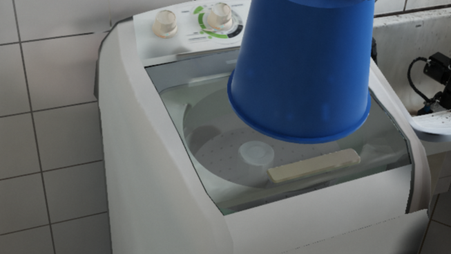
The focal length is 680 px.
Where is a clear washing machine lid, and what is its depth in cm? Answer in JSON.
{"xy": [187, 92], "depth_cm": 136.3}
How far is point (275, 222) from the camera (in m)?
1.19
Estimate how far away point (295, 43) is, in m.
1.18
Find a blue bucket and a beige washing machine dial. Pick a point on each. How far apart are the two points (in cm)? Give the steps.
Blue bucket: pixel (300, 32), depth ~ 116.3 cm
Beige washing machine dial: pixel (217, 14), depth ~ 148.7 cm
Offset across the image ~ 17.6 cm
Depth offset = 148.7 - 116.3 = 32.4 cm
Total distance = sqrt(offset across the image**2 + depth offset**2) = sqrt(17.6**2 + 32.4**2) = 36.9 cm
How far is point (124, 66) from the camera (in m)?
1.41
